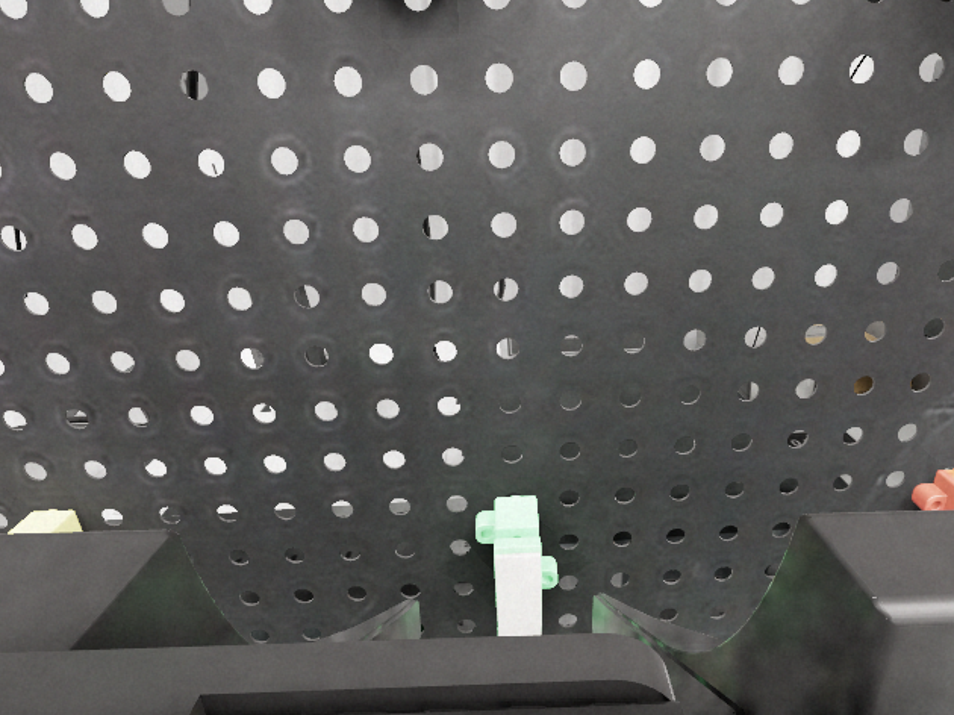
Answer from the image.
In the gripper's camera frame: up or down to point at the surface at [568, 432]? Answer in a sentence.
Camera frame says up.
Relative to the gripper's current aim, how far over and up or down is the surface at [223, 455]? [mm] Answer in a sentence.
Shift 75 millimetres left and 40 millimetres up.
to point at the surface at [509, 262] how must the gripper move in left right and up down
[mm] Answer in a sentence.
Move 2 millimetres right and 93 millimetres up.
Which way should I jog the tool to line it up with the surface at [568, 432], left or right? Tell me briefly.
Right, no doubt.
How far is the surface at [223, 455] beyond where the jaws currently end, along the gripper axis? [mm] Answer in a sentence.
It's 15 millimetres.
